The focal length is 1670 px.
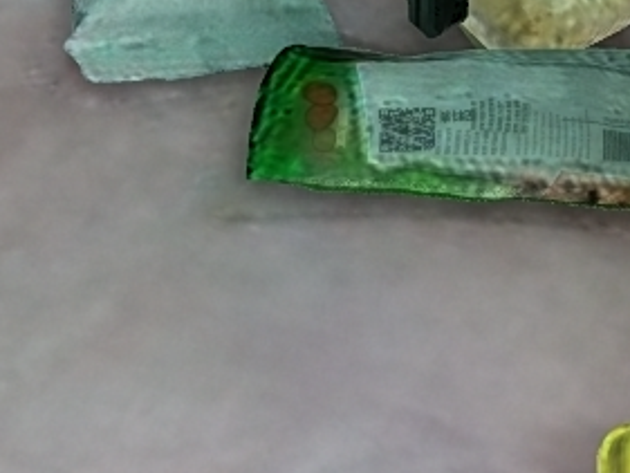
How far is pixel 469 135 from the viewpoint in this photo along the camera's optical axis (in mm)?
693

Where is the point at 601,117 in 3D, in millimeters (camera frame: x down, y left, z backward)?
(-50, -121, -698)

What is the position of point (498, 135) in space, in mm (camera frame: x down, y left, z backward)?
(-42, -76, -692)

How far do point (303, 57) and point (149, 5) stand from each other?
0.256 feet

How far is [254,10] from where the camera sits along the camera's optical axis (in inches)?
30.05

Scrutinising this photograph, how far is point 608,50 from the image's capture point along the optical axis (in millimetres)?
737

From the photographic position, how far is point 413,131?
695 mm

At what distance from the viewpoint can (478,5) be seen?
76.1 centimetres

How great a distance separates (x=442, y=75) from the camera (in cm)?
70.9

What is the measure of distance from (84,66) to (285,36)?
92mm

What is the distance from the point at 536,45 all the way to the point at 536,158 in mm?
82

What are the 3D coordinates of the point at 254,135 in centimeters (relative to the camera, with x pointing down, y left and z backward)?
(-4.2, 2.5, -70.2)

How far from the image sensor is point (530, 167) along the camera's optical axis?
2.263 feet

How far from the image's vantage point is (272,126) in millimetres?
706

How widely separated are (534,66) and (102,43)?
0.192 metres

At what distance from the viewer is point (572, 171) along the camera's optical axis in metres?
0.689
